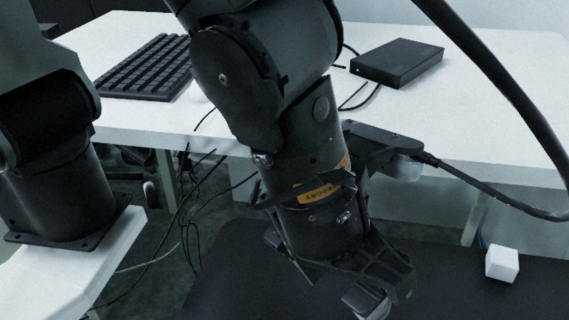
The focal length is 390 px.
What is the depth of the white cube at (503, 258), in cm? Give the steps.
True size ~ 4.1 cm
Endpoints: (498, 279), (506, 247)
Size in the image = sqrt((506 - 498)**2 + (279 - 247)**2) = 33 px
Depth = focal length * true size / size in the image = 390 * 4.1 / 33 = 48.5 cm
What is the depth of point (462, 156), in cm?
53.7
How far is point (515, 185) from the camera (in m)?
1.138
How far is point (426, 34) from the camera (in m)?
0.946
